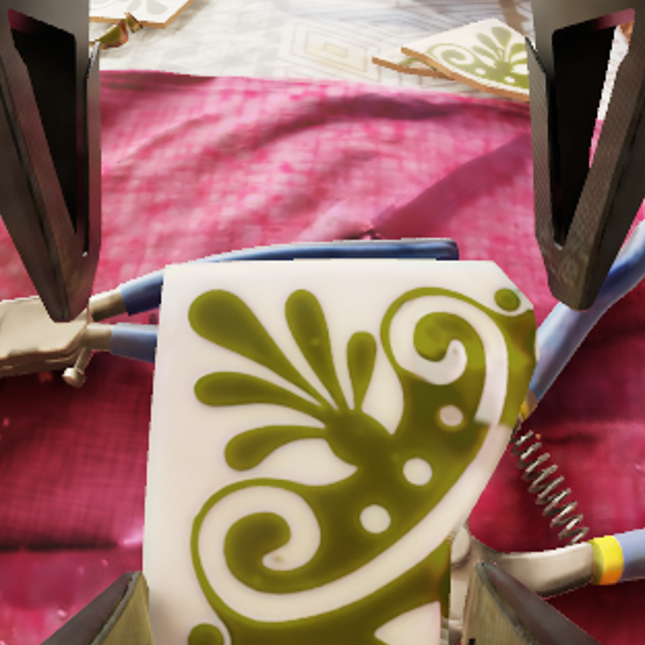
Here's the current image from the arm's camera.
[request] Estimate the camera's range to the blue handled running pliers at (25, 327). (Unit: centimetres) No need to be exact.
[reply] 19
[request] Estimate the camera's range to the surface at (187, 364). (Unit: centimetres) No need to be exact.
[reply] 11
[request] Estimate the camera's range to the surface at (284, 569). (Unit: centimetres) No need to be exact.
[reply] 9
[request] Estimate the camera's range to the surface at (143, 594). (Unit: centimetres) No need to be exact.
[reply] 9
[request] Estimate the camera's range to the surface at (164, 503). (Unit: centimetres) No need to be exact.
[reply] 10
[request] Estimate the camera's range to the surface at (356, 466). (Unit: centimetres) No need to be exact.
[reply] 10
